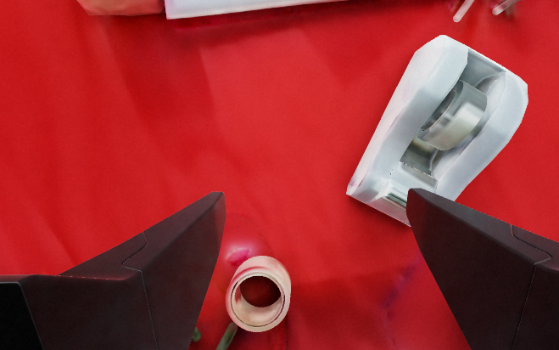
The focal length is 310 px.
Which one is deeper in the image, point (481, 226) or the white tape dispenser seen at (453, 133)?
Options: the white tape dispenser seen at (453, 133) | point (481, 226)
Answer:
the white tape dispenser seen at (453, 133)
Camera-to-beige masking tape roll seen at (235, 308) range?
Options: 13.8 inches | 7.3 inches
Answer:
7.3 inches
Depth check: which is nearer the camera, point (399, 188) or point (167, 313)?
Options: point (399, 188) | point (167, 313)
Answer:
point (167, 313)
Please report the distance between the lens and point (468, 176).
Options: 4.1 inches | 6.2 inches
Answer:
6.2 inches
At what distance from the camera does point (74, 290) appear?
Options: 1.8 inches | 3.4 inches
Answer:
1.8 inches
